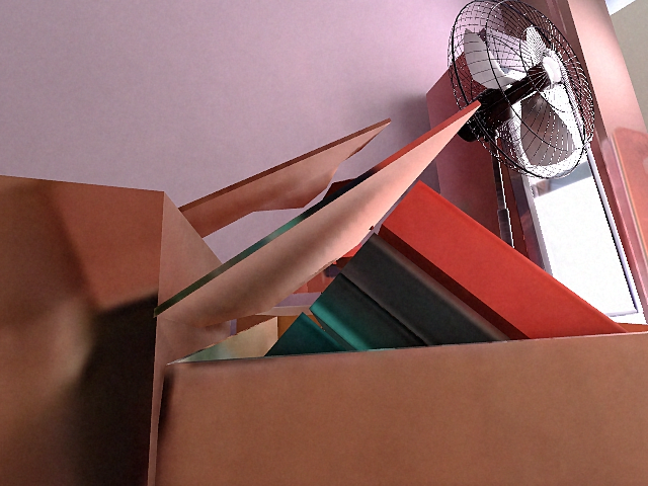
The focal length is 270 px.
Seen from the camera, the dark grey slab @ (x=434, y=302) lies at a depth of 22 cm.
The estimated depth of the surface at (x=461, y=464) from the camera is 18 cm.
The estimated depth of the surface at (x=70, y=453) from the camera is 14 cm.
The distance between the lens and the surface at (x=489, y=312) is 22 cm.
